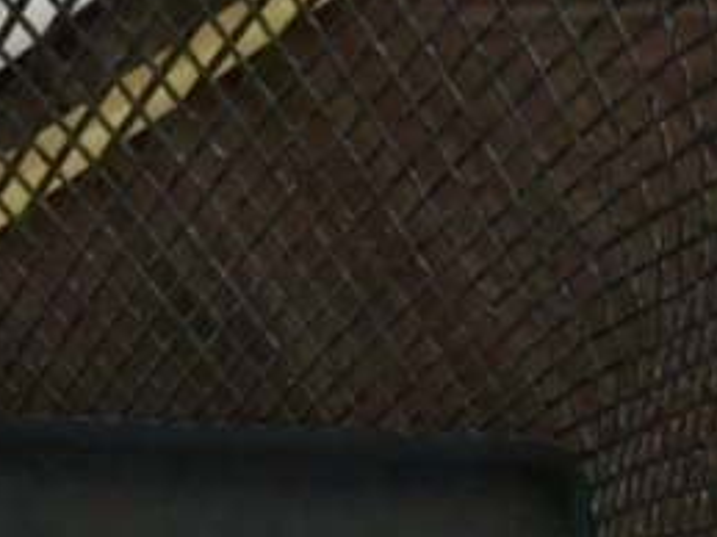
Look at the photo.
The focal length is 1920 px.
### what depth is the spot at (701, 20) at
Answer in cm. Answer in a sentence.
In camera coordinates, the spot at (701, 20) has a depth of 27.8 cm.

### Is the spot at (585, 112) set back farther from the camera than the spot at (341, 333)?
Yes.

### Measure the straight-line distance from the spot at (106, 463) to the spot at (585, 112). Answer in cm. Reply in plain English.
Straight-line distance, the spot at (106, 463) to the spot at (585, 112): 12.2 cm.

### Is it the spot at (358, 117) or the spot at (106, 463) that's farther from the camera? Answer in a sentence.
Measured from the camera, the farther of the spot at (358, 117) and the spot at (106, 463) is the spot at (106, 463).

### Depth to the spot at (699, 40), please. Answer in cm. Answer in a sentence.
Along the camera's viewing axis, the spot at (699, 40) is 12.8 cm out.

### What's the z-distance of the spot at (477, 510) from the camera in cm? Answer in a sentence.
In camera coordinates, the spot at (477, 510) has a depth of 15.6 cm.

